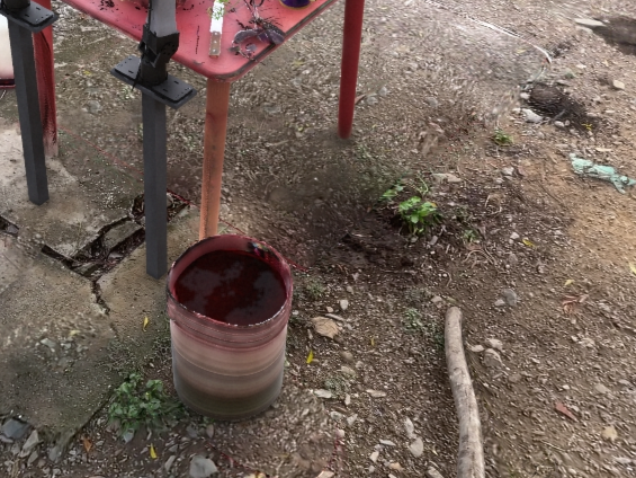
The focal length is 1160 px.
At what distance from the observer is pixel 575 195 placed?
369.9 centimetres

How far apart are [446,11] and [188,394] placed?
2.06 m

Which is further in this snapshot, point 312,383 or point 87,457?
point 312,383

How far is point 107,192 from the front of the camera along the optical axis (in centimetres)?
351.4

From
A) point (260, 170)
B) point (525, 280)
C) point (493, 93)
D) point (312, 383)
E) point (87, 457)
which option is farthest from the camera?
point (493, 93)

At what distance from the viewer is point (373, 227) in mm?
3553

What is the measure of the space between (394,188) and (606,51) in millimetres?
1192

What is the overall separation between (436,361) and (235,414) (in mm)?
586

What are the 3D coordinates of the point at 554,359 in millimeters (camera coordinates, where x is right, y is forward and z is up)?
(654, 3229, -330)

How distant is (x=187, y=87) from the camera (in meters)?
2.78

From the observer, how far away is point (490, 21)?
434.4 centimetres

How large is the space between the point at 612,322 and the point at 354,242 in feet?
2.57

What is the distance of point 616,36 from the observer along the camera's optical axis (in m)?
4.37

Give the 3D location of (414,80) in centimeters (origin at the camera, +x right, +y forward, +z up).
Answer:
(34.1, 404.8, 55.6)

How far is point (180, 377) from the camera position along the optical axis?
294.4cm

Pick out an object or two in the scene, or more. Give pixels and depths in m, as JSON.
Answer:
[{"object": "long wooden stick", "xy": [459, 386], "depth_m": 2.942}, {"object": "uprooted purple plant", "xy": [270, 31], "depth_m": 2.960}]

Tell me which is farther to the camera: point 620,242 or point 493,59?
point 493,59

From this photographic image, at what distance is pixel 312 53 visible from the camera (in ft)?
13.46
